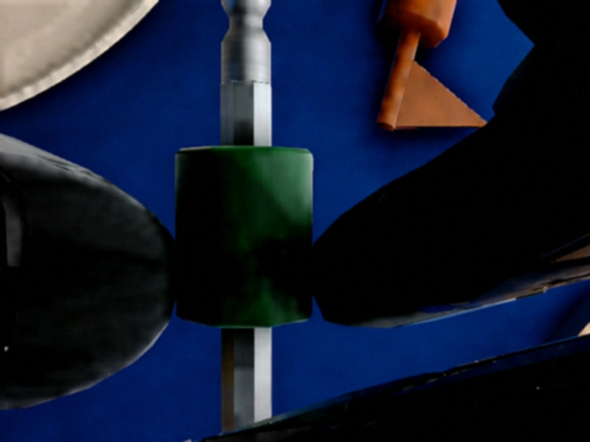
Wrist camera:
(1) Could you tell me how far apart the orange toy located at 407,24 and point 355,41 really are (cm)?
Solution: 1.7 centimetres.
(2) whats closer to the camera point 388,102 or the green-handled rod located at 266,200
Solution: The green-handled rod located at 266,200.
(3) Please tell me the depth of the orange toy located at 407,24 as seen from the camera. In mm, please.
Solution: 191 millimetres.
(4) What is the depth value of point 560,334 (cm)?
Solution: 19.4 centimetres.
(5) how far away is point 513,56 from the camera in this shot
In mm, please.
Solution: 213 millimetres.
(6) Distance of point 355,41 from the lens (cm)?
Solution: 20.1 centimetres.
